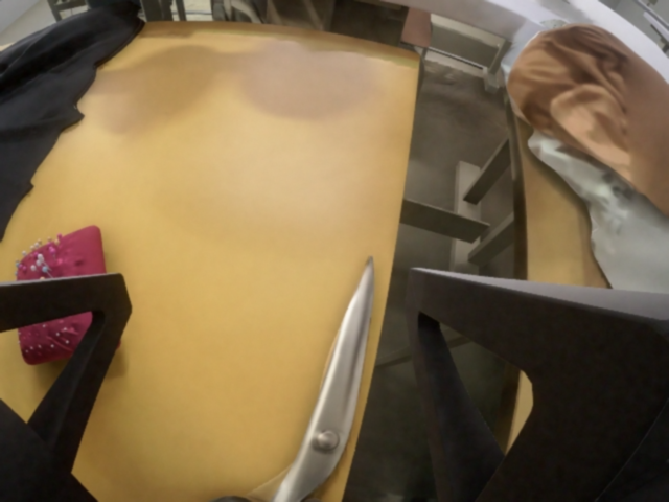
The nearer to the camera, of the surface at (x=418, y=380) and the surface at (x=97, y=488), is the surface at (x=418, y=380).
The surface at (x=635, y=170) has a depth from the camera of 20.9 cm.
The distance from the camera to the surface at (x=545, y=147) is 25.6 cm.
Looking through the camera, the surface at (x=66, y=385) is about 6.4 cm away.
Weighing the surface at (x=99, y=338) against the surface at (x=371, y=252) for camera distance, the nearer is the surface at (x=99, y=338).
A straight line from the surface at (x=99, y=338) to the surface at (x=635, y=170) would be 38.6 cm long.
